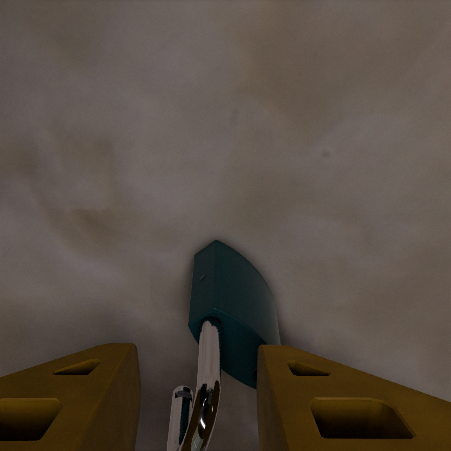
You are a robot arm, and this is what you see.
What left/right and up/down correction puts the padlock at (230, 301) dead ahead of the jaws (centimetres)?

0.6 cm right; 0.2 cm up

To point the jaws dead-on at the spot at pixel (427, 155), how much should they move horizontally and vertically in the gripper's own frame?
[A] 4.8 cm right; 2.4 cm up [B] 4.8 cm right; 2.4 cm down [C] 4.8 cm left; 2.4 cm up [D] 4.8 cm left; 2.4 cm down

A

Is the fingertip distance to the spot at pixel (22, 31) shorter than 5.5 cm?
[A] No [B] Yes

A

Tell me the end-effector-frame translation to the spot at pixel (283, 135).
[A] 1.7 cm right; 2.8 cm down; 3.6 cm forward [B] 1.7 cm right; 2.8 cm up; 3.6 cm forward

B

